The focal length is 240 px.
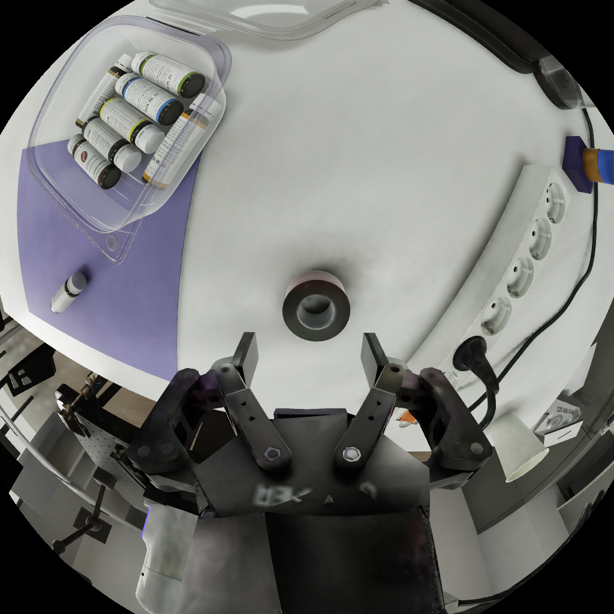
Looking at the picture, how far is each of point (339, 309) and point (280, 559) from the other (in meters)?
0.163

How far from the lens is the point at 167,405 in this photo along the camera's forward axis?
0.087 meters

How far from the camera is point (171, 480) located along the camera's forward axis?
6.4cm

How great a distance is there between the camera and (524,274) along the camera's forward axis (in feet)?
0.533

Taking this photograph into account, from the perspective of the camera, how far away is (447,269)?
0.630ft

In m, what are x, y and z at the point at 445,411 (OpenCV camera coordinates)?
(0.060, 0.045, 0.087)

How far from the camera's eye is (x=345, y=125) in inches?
5.68

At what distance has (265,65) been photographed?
11.9 cm

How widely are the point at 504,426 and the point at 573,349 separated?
0.667 feet

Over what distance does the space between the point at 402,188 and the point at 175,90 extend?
0.192 metres

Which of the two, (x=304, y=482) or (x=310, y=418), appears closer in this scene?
(x=304, y=482)

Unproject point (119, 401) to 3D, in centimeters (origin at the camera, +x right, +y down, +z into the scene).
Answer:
(-143.1, 72.1, 136.5)

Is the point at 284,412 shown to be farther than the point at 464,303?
No

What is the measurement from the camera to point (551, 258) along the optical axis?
181mm

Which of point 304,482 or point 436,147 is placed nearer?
point 304,482

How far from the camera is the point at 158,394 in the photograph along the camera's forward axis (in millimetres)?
262

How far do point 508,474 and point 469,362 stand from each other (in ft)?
0.915
